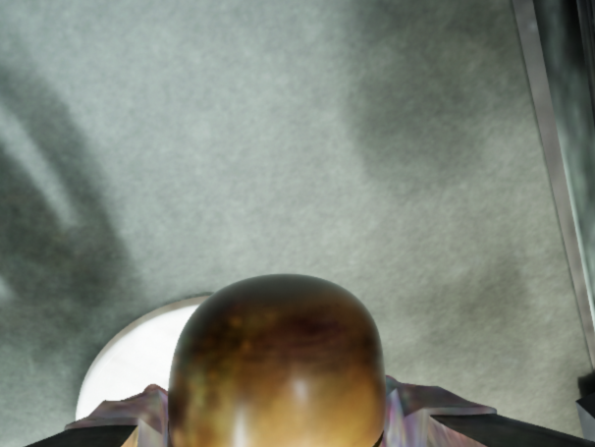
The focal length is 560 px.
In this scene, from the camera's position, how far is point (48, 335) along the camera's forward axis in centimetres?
24.3

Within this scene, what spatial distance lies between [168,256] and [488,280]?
159 millimetres

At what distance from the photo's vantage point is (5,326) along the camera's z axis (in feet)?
0.776

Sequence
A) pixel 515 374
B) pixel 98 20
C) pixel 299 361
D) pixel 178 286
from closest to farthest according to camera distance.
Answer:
pixel 299 361 < pixel 98 20 < pixel 178 286 < pixel 515 374

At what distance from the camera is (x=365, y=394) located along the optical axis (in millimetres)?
99

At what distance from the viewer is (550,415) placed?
1.105 ft

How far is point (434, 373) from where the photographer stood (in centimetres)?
30.5

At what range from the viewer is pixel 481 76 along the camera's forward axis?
252mm

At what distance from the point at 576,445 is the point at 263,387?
45 millimetres

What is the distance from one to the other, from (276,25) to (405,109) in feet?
0.217

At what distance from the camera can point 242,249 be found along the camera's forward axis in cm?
25.2

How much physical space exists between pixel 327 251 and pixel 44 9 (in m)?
0.154

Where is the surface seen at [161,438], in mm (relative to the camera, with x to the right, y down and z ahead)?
(-25, 39, 97)

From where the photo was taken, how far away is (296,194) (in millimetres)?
250

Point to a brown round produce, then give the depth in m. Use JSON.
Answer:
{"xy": [316, 401], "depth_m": 0.092}

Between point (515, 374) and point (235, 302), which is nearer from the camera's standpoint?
point (235, 302)

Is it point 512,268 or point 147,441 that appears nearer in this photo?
point 147,441

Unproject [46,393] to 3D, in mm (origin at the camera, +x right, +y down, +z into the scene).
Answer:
(-122, 83, 253)
